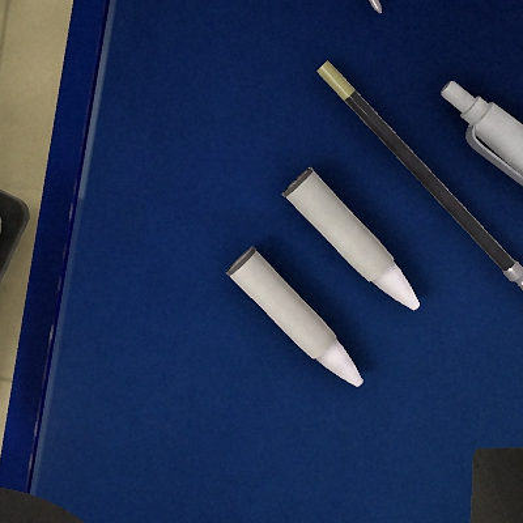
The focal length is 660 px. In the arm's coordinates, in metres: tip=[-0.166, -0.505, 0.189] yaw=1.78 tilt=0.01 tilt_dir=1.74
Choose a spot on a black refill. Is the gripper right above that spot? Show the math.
Black refill: at (501, 258)
Going straight down, the gripper lands at: (189, 341)
Error right in the picture ≈ 0.096 m
Error up in the picture ≈ 0.027 m
Picture right, in the arm's axes = (cos(yaw), sin(yaw)) = (cos(1.78), sin(1.78)) = (-0.208, 0.978)
Picture up, in the arm's axes = (-sin(yaw), cos(yaw)) = (-0.978, -0.208)
Move = error right × picture right + error up × picture up = 0.096 × (-0.208, 0.978) + 0.027 × (-0.978, -0.208) = (-0.046, 0.088) m
New position = tip + move = (-0.166, -0.505) + (-0.046, 0.088) = (-0.212, -0.417) m
Length of the move = √((-0.046)² + 0.088²) = 0.099 m
Lined up (within 0.02 m)? 0.099 ≥ 0.02, so no
